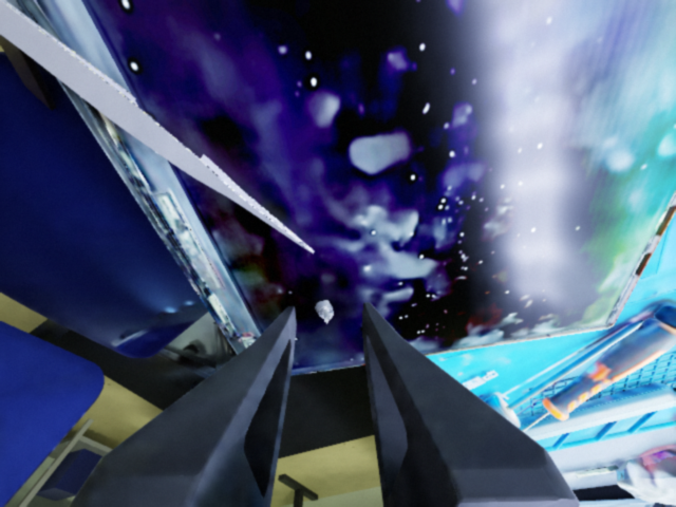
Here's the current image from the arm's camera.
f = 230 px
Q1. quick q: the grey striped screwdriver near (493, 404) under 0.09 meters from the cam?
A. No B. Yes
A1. A. No

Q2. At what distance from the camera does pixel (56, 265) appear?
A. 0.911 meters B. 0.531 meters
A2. B. 0.531 meters

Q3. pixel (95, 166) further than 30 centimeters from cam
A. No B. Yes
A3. B. Yes

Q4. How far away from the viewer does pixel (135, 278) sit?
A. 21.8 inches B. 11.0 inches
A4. A. 21.8 inches

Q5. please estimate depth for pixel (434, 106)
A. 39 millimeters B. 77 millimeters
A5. B. 77 millimeters

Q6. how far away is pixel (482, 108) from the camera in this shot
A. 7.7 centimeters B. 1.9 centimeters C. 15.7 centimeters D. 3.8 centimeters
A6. A. 7.7 centimeters

